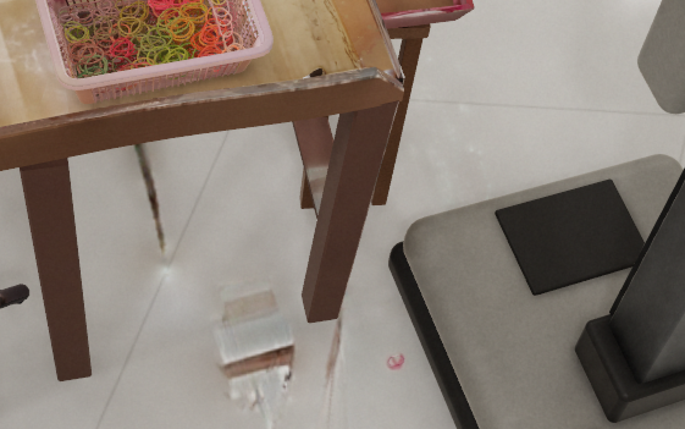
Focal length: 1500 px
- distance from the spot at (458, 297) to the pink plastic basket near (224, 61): 0.7 m
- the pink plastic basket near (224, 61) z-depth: 1.6 m
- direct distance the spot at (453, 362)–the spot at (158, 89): 0.7 m
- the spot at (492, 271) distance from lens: 2.2 m
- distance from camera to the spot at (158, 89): 1.7 m
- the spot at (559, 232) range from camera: 2.2 m
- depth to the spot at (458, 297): 2.2 m
